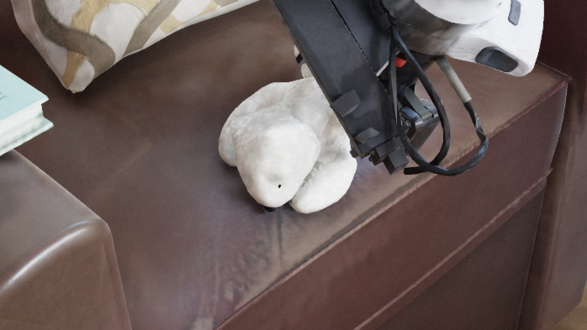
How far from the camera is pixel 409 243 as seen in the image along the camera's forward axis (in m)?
1.072

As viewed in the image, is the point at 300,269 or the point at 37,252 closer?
the point at 37,252

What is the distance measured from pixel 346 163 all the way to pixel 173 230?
155mm

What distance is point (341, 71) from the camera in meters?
0.786

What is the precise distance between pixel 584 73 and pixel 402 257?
302mm

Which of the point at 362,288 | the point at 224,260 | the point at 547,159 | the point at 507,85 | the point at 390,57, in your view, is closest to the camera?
the point at 390,57

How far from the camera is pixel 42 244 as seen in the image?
681 mm

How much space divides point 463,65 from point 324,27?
408 mm

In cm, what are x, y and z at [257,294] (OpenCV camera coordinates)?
(-2.9, 10.3, 92.9)

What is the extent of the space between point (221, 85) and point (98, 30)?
0.124m

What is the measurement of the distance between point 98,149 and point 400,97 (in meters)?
0.293

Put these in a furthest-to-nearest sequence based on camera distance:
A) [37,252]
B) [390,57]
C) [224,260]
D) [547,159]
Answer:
[547,159]
[224,260]
[390,57]
[37,252]

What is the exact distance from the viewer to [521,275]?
1372 mm

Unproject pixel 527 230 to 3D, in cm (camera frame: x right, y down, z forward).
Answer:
(26.5, 7.4, 132.1)

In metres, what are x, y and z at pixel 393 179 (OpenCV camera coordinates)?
(0.089, 0.013, 1.029)

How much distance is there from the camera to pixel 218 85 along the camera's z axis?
108.4cm

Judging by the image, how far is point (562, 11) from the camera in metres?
1.195

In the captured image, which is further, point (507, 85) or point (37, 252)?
point (507, 85)

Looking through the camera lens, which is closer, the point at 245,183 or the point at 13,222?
the point at 13,222

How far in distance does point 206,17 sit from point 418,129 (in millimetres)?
345

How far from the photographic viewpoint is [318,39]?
791 millimetres

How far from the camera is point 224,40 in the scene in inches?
45.13

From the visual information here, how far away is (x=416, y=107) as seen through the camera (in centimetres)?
87.8
